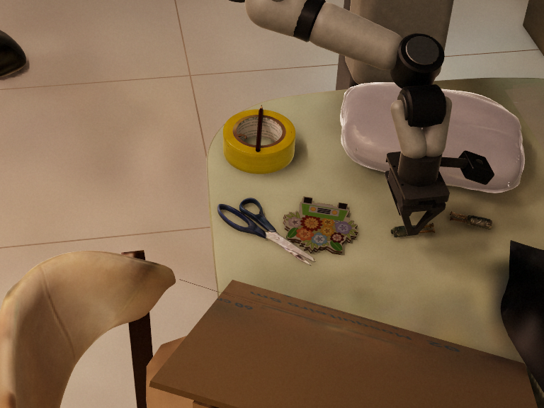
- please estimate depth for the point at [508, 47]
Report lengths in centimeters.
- 320 cm from the camera.
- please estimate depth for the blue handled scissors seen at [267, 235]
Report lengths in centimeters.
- 144 cm from the camera.
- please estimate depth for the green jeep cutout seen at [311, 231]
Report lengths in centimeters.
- 144 cm from the camera.
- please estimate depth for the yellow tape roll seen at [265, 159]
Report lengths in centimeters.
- 153 cm from the camera.
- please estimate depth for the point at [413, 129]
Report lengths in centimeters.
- 131 cm from the camera.
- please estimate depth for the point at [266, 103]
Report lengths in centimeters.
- 169 cm from the camera.
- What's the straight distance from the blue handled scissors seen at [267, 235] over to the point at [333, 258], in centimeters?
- Estimated: 10 cm.
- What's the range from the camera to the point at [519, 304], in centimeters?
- The point at [519, 304] sits about 130 cm away.
